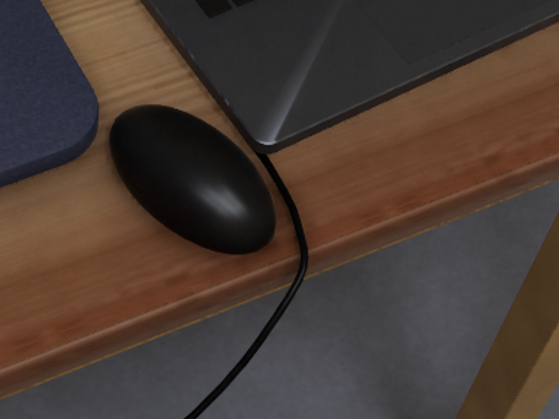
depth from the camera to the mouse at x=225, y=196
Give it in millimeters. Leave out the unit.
768
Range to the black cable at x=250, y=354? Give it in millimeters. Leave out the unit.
782
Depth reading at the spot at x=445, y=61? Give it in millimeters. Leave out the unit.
854
